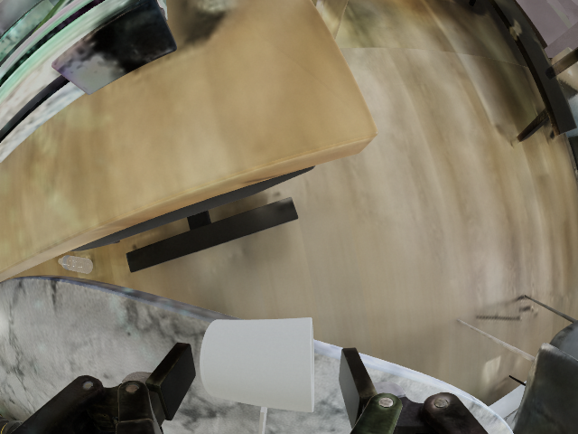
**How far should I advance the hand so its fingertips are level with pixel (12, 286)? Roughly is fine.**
Roughly 2 centimetres.

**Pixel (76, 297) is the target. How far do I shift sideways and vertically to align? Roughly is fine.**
Left 15 centimetres / up 1 centimetre.

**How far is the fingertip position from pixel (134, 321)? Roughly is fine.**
Roughly 9 centimetres.

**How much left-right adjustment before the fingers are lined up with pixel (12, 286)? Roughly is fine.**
Left 26 centimetres.

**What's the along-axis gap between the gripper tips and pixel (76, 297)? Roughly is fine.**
Roughly 2 centimetres.

